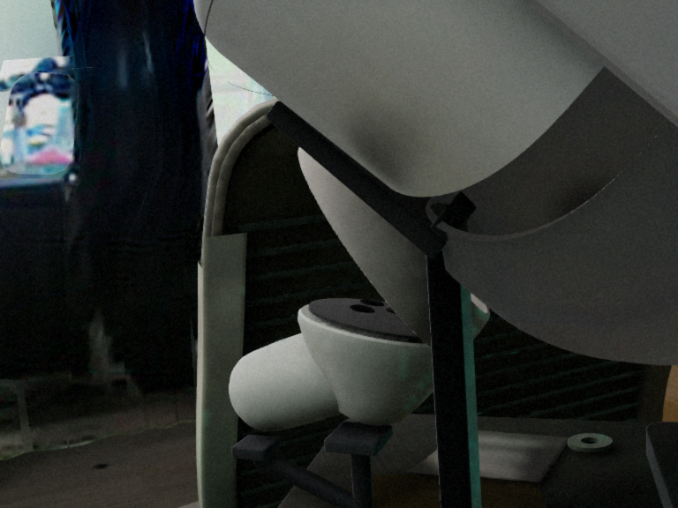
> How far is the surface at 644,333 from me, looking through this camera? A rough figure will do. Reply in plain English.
5 inches from the camera.
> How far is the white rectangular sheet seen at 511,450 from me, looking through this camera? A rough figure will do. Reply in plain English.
13 inches from the camera.
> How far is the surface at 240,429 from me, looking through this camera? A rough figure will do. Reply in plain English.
21 inches from the camera.
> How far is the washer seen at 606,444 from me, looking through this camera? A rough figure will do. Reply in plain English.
13 inches from the camera.
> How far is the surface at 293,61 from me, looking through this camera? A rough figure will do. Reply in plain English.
6 inches from the camera.
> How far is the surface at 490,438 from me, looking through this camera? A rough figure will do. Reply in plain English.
13 inches from the camera.
